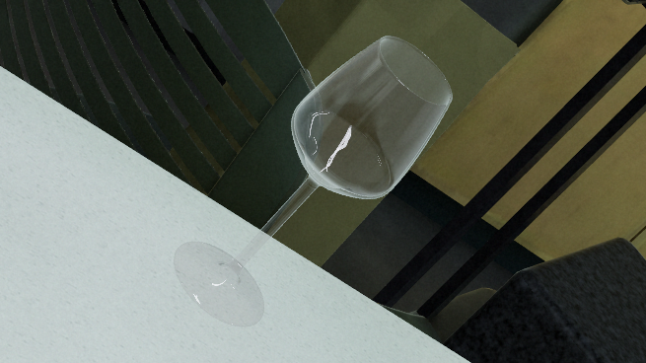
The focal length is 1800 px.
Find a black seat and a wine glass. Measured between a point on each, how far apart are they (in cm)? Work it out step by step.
Black seat: at (275, 180), depth ≈ 139.4 cm
Wine glass: at (341, 129), depth ≈ 115.6 cm
Difference in the image plane ≈ 7.0 cm
Depth difference = 139.4 - 115.6 = 23.8 cm
Total distance = √(difference in the image plane² + depth difference²) = √(7.0² + 23.8²) = 24.8 cm
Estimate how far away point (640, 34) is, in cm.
236.0
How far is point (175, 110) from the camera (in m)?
3.225
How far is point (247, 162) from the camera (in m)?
1.402
